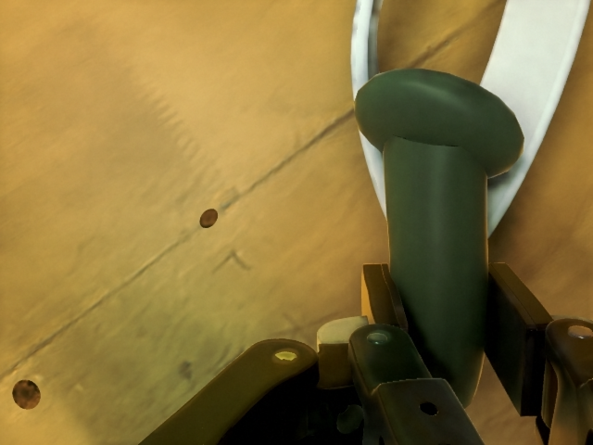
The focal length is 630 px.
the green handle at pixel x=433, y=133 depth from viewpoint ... 140 mm.
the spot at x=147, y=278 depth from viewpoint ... 193 mm.
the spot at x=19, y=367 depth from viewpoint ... 194 mm.
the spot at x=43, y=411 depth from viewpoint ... 194 mm.
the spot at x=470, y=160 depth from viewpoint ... 143 mm.
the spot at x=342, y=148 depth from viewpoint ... 192 mm.
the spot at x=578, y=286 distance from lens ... 193 mm.
